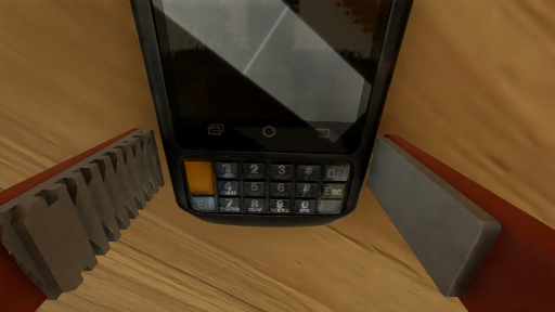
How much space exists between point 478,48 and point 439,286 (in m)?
0.089

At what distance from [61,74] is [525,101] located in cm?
18.6

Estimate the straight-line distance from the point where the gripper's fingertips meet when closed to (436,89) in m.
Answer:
0.075

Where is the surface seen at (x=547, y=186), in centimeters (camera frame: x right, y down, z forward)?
(13.3, 1.5, 11.0)

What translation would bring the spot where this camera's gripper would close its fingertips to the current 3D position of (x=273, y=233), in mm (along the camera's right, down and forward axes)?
(2, 41, 46)

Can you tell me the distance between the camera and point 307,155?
72 millimetres

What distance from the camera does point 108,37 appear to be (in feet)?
0.268

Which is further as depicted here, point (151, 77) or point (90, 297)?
point (90, 297)

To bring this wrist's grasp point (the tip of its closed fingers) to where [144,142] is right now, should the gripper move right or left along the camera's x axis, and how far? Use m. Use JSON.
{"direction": "left", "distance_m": 0.035}

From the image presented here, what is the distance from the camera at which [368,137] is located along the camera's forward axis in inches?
2.73

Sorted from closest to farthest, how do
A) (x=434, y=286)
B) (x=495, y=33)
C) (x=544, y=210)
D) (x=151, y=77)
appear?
(x=151, y=77) → (x=495, y=33) → (x=544, y=210) → (x=434, y=286)

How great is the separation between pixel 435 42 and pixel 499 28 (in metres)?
0.023

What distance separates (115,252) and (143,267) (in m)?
0.017

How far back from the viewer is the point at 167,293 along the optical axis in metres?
0.140

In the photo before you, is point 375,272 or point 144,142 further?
point 375,272

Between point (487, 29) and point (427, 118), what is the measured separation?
0.035m

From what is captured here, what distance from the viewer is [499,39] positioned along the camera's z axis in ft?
0.273

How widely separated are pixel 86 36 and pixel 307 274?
0.154 meters

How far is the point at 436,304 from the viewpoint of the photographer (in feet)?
0.484

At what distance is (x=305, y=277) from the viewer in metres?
0.136

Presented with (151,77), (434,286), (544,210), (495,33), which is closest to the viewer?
(151,77)

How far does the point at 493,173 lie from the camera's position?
0.351ft

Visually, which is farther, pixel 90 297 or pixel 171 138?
pixel 90 297

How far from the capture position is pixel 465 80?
8.9cm

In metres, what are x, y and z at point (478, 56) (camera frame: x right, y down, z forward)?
(0.077, -0.038, 0.085)

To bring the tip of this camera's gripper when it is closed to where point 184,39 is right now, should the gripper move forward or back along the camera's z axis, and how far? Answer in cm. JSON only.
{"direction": "back", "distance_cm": 1.8}

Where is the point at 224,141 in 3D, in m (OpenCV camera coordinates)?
(-0.016, -0.005, 0.070)
